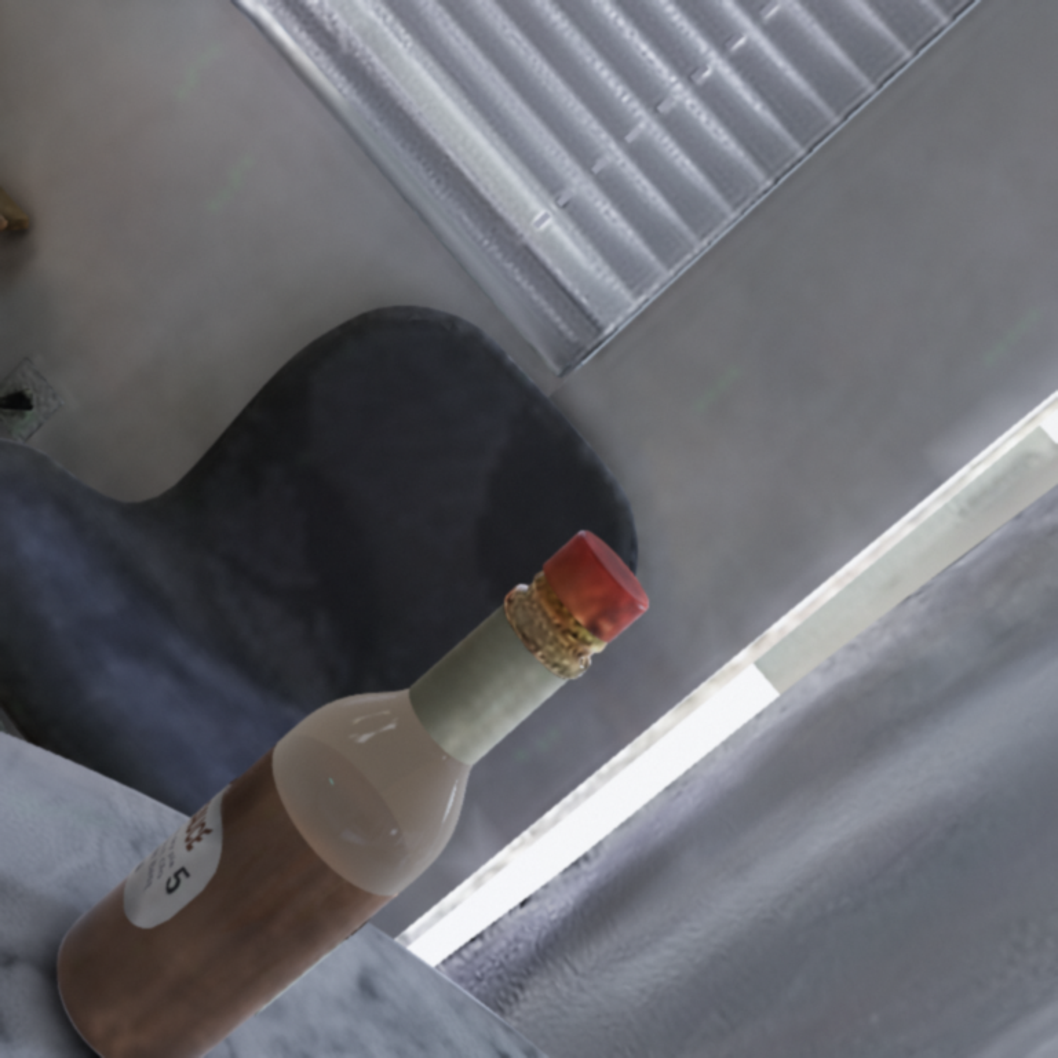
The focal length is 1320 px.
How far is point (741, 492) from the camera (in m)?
1.412
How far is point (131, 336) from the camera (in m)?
1.582
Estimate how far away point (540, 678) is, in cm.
31.0
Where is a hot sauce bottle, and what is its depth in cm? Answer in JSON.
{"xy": [305, 872], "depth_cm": 31.1}
